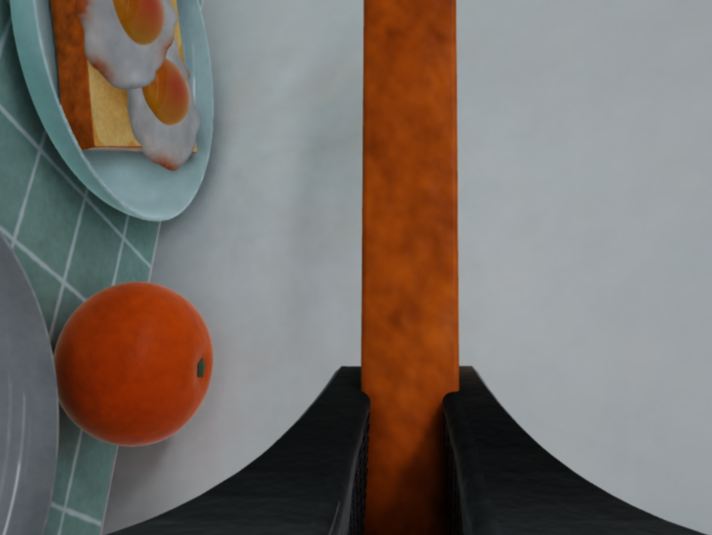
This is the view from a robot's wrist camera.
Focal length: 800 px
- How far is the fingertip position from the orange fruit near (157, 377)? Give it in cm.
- 22.5 centimetres
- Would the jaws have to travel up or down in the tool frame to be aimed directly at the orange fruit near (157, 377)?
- down
